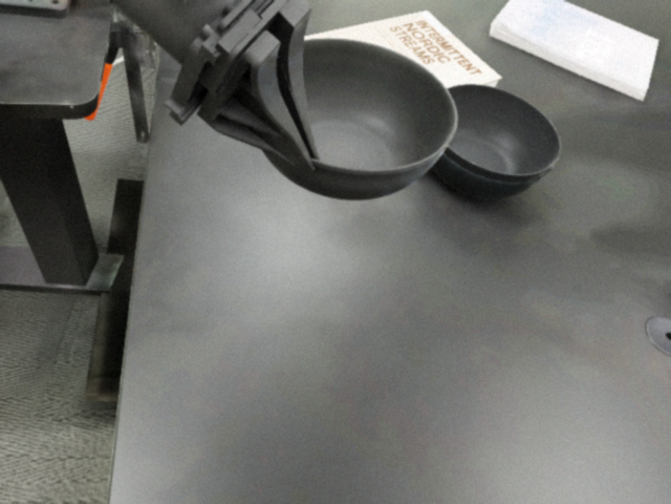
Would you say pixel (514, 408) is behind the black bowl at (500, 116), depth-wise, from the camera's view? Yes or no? no
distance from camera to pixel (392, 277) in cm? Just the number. 60.9
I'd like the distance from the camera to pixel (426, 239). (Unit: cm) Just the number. 65.2
